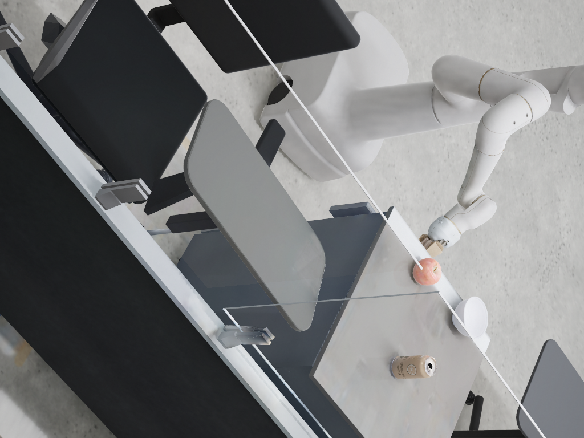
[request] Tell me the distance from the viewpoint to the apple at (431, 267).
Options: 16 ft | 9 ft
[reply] 16 ft
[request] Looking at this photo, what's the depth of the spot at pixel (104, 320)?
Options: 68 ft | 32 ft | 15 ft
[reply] 15 ft
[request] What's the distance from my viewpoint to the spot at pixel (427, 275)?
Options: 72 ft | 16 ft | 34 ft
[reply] 16 ft
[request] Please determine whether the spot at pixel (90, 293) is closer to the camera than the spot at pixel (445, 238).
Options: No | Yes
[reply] Yes
